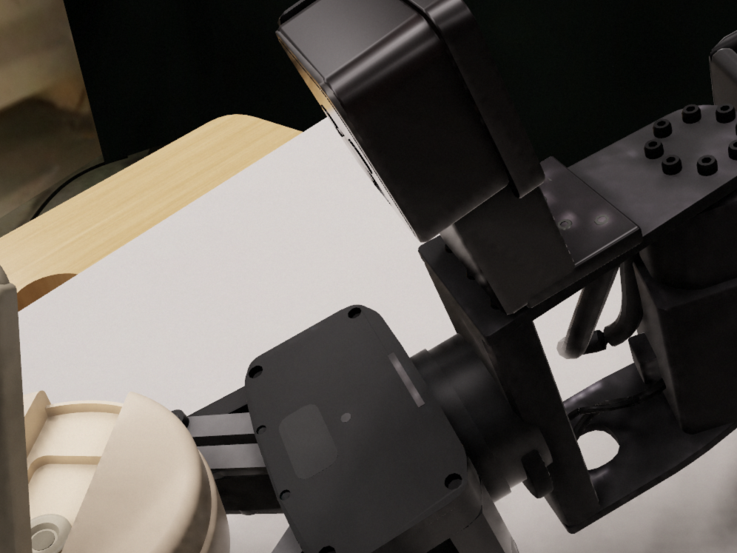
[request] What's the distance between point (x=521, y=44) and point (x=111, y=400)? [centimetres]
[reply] 123.2
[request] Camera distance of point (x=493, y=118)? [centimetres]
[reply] 15.2
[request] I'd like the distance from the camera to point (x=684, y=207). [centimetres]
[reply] 19.5
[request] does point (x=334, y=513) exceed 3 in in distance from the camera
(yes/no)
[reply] Yes
